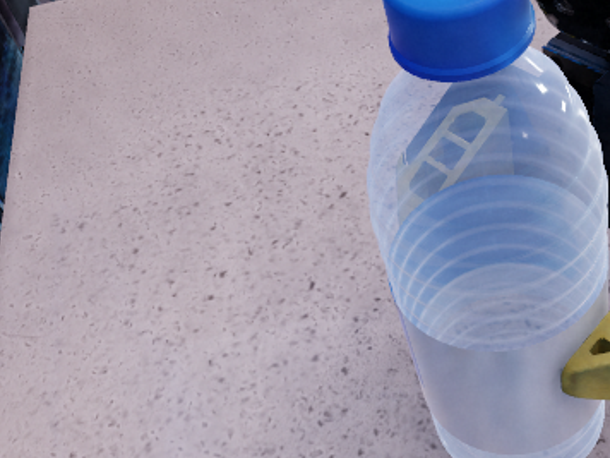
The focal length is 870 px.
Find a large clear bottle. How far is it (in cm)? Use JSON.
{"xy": [475, 203], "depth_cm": 20.1}
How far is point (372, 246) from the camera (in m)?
0.422
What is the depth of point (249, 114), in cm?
49.6
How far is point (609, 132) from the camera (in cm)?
28.9
